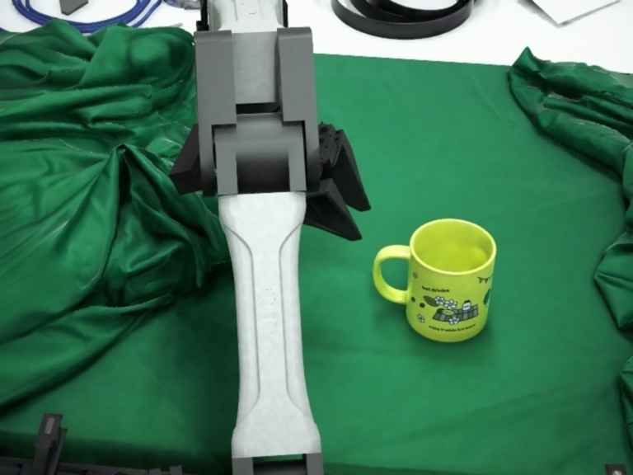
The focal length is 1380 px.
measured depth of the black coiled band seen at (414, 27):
1.9 meters.
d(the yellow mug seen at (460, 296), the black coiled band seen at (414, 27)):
0.6 meters.
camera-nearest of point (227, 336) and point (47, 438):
Point (47, 438).
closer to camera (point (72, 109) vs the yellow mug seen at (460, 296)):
The yellow mug seen at (460, 296).
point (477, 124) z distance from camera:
1.7 meters.
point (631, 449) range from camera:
1.3 meters.
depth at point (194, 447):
1.3 meters.
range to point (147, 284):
1.4 meters.
